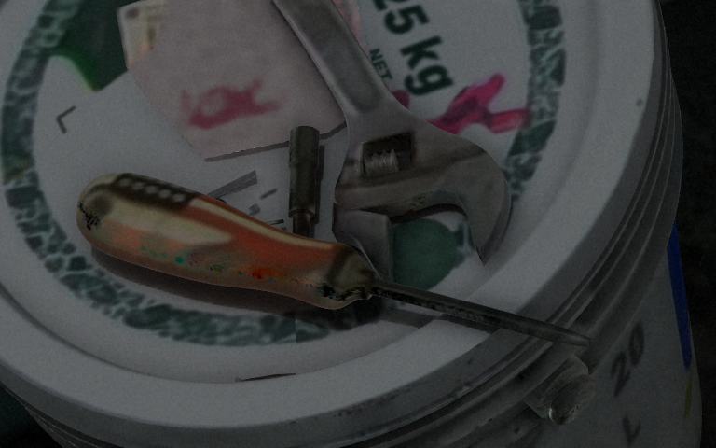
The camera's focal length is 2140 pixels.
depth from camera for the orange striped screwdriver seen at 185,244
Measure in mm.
778 mm

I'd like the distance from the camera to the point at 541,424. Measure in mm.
835 mm

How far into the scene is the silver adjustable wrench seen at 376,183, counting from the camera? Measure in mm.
794 mm

